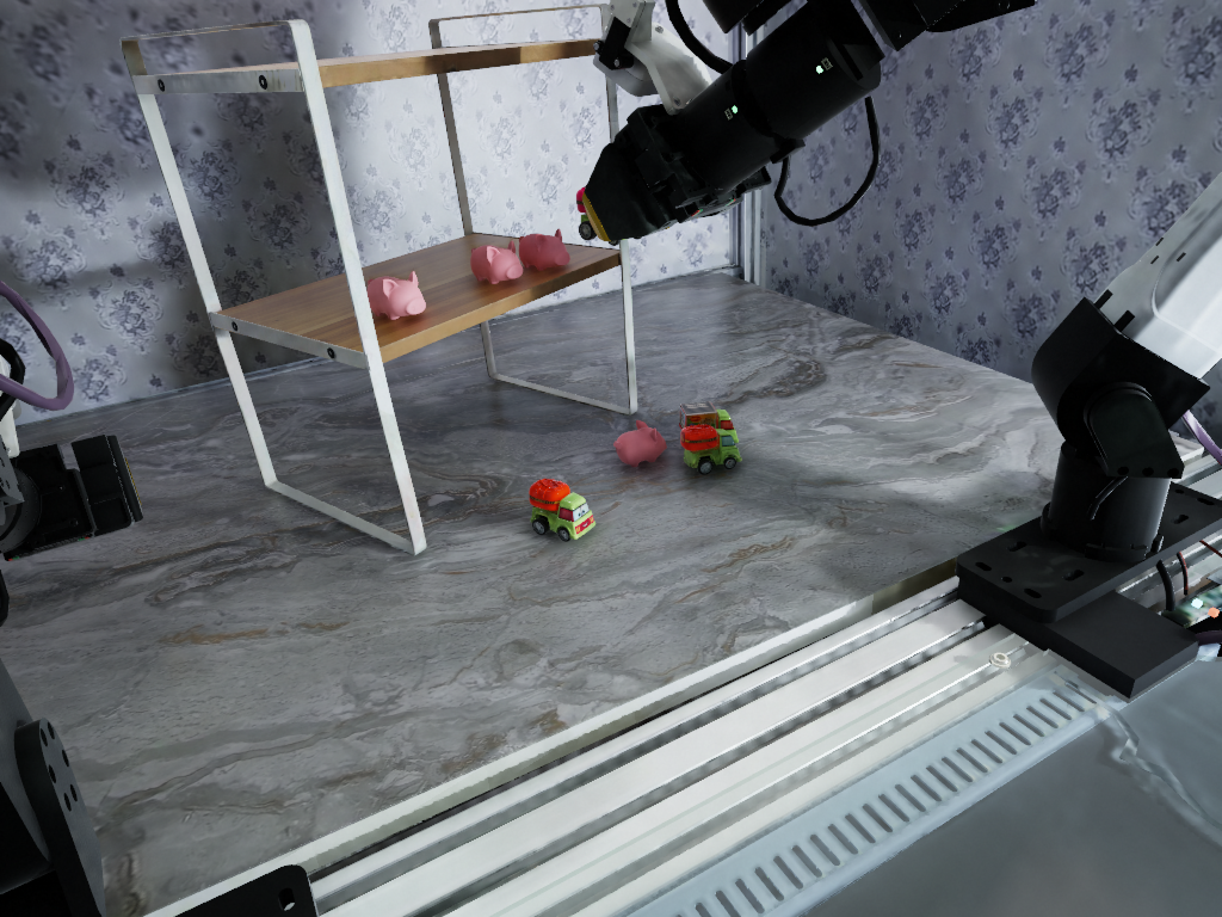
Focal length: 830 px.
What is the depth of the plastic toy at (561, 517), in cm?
63.3
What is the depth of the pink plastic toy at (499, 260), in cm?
72.6
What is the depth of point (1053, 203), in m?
0.850
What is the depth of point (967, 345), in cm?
99.1
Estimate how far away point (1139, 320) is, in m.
0.456
